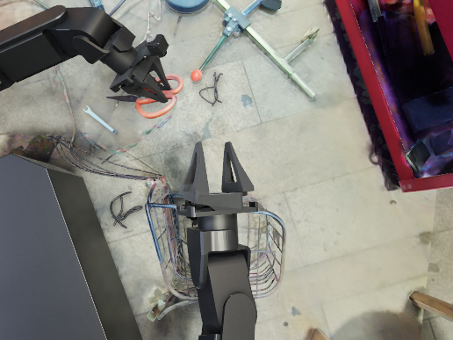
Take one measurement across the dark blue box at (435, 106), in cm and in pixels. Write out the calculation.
Physical size ≈ 7.4 cm
Opposite edges: (431, 94), (441, 122)
Size in the image = √((441 - 431)² + (122 - 94)²) = 30 px
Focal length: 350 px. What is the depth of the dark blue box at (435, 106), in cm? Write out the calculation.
Depth = focal length × physical size / size in the image = 350 × 7.4 / 30 = 86.3 cm
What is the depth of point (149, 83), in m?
0.635
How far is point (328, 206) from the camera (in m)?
0.947
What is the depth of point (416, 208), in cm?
93.7
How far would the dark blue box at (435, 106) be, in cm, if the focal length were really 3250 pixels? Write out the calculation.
Depth = focal length × physical size / size in the image = 3250 × 7.4 / 30 = 801.7 cm
